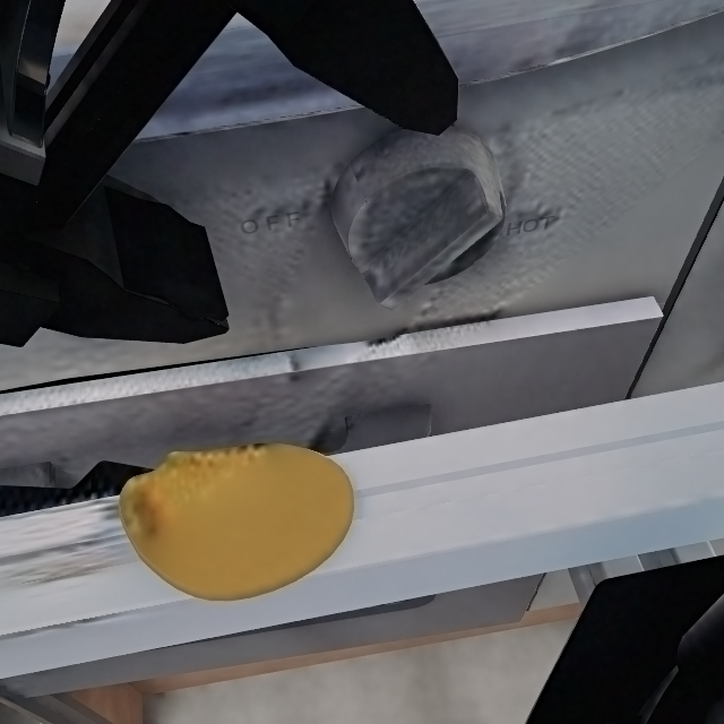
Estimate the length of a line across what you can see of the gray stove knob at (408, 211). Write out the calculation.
Real size ≈ 4.0 cm
Opposite edges: (345, 246), (496, 163)
Size in the image = √((496 - 345)² + (246 - 163)²) = 172 px
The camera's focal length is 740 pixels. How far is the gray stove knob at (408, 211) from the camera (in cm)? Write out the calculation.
Depth = focal length · real size / size in the image = 740 · 4.0 / 172 = 17.2 cm
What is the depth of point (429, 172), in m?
0.17
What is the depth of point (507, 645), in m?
0.71
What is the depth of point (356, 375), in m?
0.23
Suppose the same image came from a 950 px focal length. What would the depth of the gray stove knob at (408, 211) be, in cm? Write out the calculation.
Depth = focal length · real size / size in the image = 950 · 4.0 / 172 = 22.1 cm
